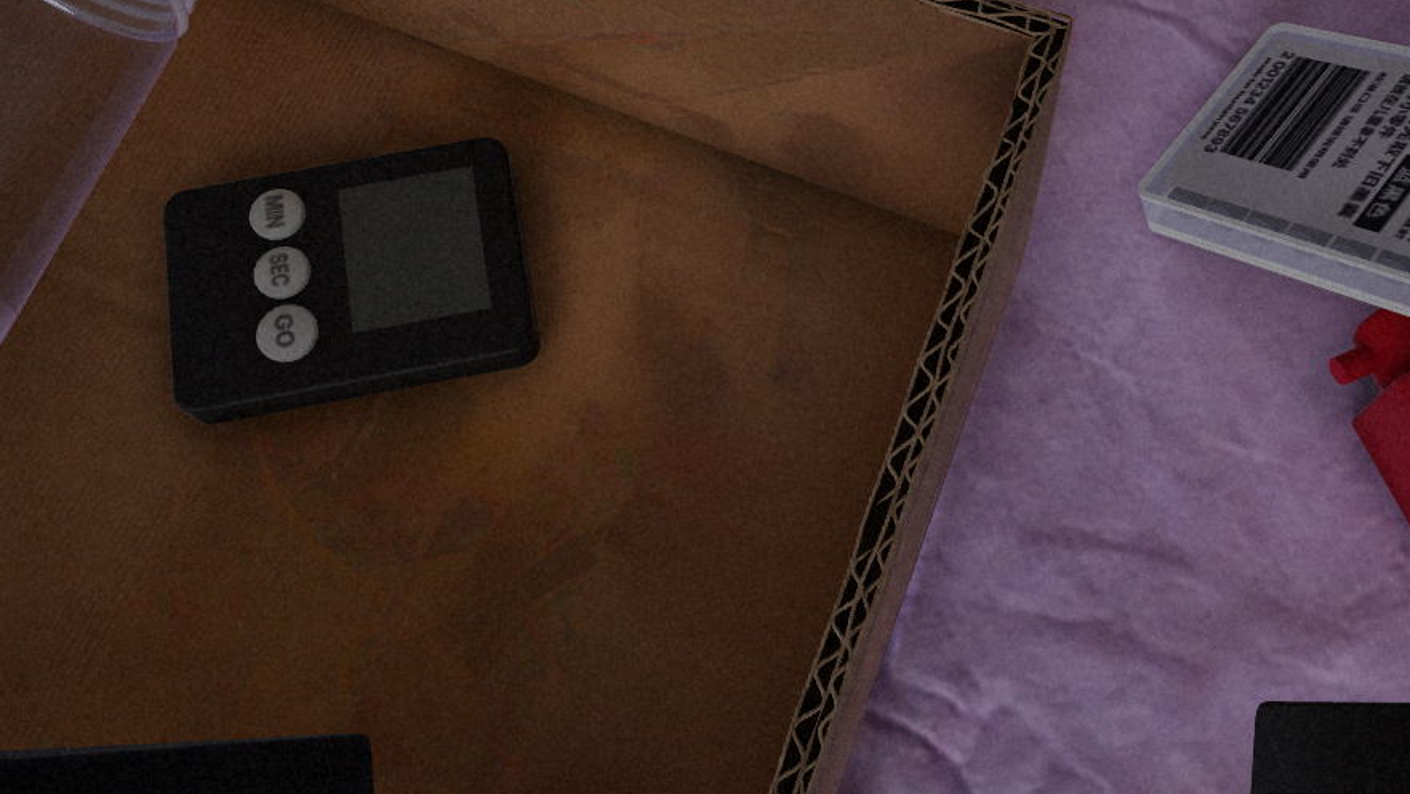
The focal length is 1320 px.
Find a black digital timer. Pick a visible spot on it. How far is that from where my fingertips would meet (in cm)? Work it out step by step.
Where the fingertips would meet: at (813, 784), depth ≈ 12.9 cm
Black digital timer: at (367, 239), depth ≈ 24.8 cm
Ahead = object depth - fingertip depth = 24.8 - 12.9 = 11.9 cm
Right of the fingertips ≈ -8.4 cm
Down from the fingertips ≈ -7.1 cm
Distance = sqrt(ahead^2 + right^2 + down^2) = sqrt(11.9^2 + (-8.4)^2 + (-7.1)^2) = 16.2 cm
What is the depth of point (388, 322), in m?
0.243
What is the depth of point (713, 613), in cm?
23.5
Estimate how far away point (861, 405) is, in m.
0.246
